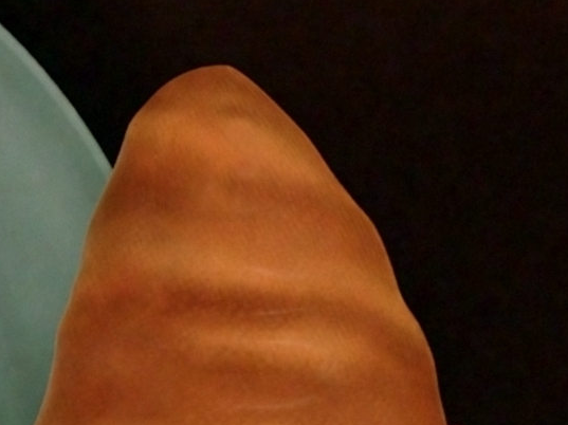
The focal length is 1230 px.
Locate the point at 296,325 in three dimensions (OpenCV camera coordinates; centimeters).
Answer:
(0.2, 1.6, 17.8)

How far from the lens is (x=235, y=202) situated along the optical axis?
0.184 m

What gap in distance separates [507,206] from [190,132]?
0.109 meters

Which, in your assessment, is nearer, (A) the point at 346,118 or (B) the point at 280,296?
(B) the point at 280,296

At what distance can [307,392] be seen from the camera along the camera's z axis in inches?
6.91

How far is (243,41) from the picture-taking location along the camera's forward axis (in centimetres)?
28.0

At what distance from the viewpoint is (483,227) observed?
10.90 inches

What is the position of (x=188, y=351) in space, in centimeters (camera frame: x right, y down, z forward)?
(-1.4, 2.0, 17.5)

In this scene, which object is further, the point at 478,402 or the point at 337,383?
the point at 478,402

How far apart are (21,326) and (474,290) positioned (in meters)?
0.101

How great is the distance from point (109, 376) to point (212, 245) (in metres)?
0.024

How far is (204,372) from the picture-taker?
174 millimetres

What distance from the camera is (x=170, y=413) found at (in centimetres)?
17.3

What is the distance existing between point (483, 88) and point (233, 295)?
0.122m

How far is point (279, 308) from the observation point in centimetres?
17.9

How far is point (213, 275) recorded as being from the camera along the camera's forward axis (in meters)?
0.178

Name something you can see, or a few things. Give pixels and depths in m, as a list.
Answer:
- croissant (282, 412): 0.174 m
